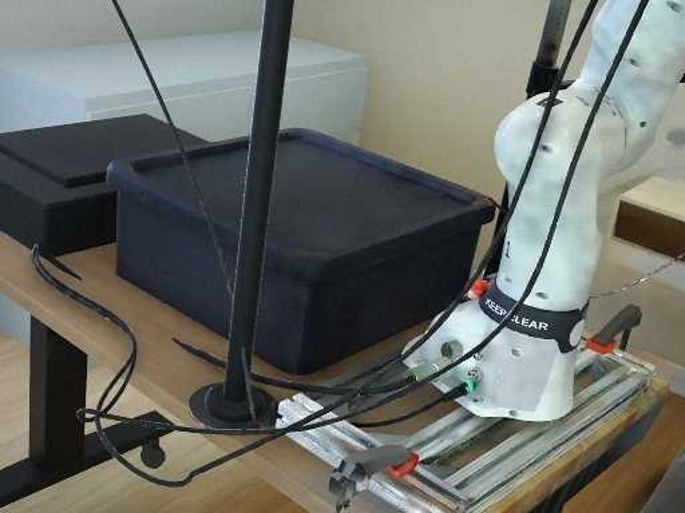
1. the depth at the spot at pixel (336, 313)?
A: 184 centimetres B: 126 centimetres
B
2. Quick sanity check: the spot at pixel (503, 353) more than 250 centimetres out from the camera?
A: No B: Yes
A
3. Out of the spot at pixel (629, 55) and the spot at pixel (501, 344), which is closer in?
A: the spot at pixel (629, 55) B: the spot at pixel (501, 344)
A
